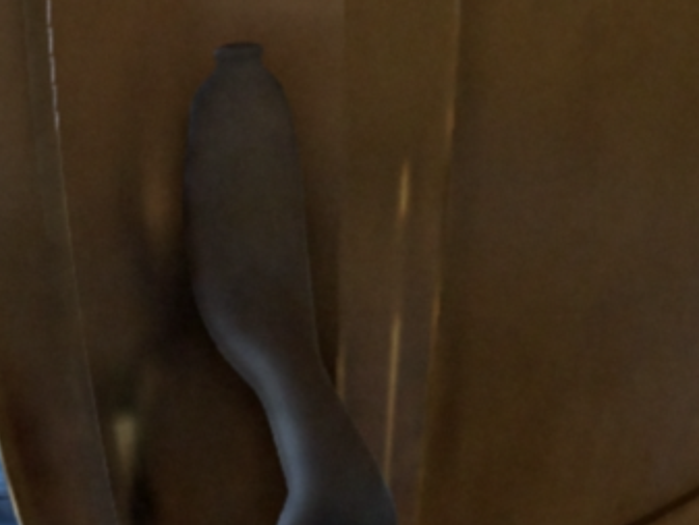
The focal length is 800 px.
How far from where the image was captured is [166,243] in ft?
0.24

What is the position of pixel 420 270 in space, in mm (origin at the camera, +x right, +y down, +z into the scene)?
(9, 1, 97)

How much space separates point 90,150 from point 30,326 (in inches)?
0.73

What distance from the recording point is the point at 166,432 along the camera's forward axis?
80mm

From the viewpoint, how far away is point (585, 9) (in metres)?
0.10

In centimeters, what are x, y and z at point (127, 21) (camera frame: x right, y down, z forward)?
(-1.8, -2.0, 6.2)

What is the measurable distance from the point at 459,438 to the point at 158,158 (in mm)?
71

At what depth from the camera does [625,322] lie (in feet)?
0.42

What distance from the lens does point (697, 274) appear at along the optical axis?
0.444ft

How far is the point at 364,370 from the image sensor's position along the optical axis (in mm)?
93

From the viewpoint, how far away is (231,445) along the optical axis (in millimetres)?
84

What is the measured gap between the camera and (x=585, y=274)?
0.392ft

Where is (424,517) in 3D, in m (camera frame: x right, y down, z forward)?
(0.012, 0.041, 0.123)

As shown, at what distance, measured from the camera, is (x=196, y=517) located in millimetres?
86
